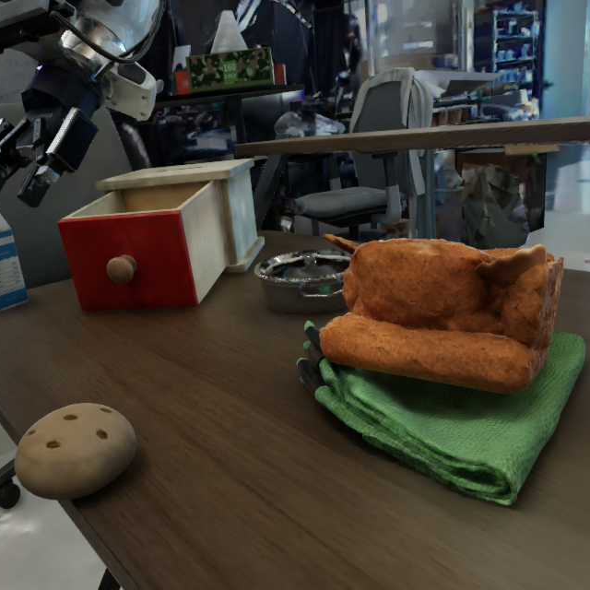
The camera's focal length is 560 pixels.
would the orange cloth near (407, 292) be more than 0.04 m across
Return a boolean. True
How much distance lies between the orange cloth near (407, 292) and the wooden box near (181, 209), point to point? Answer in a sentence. The actual distance between the orange cloth near (407, 292) and the wooden box near (181, 209) is close to 0.269 m.
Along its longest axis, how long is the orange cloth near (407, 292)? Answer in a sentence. The estimated length of the orange cloth near (407, 292) is 0.098 m.
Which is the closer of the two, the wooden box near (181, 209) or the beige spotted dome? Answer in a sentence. Out of the wooden box near (181, 209) and the beige spotted dome, closest to the camera is the beige spotted dome.
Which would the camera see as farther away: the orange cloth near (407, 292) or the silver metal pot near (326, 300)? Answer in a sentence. Of the orange cloth near (407, 292) and the silver metal pot near (326, 300), the one sitting further away is the silver metal pot.
